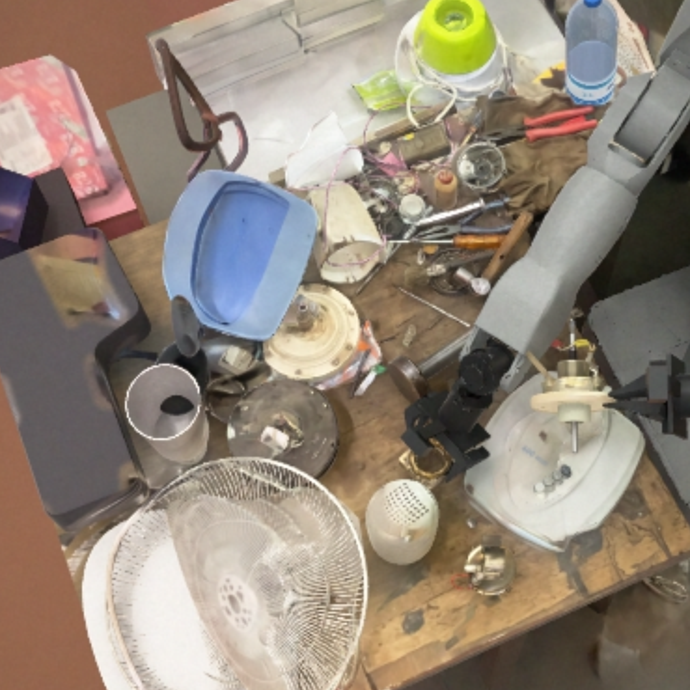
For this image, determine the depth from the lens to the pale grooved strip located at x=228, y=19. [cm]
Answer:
239cm
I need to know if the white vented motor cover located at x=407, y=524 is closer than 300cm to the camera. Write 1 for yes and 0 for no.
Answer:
1
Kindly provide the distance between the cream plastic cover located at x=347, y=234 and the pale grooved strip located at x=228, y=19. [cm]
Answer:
54cm
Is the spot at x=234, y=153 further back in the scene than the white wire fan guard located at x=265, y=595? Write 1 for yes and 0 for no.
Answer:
1
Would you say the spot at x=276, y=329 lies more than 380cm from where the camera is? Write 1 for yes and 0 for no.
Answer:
0
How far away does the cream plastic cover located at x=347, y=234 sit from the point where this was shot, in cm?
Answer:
213cm
